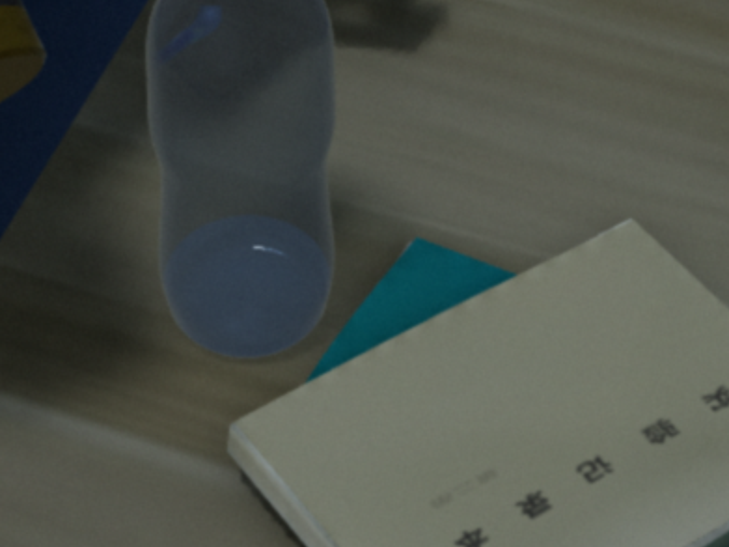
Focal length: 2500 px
Operator: What's the z-distance of the clear water bottle @ (209,109) from the camera? Round it.
Robot: 35 inches
Operator: Given pixel (424,66) and pixel (584,426), return the one farther from the camera.
Robot: pixel (424,66)
Operator: What's the depth of pixel (84,299) in this frame? Round it.
Robot: 40 inches
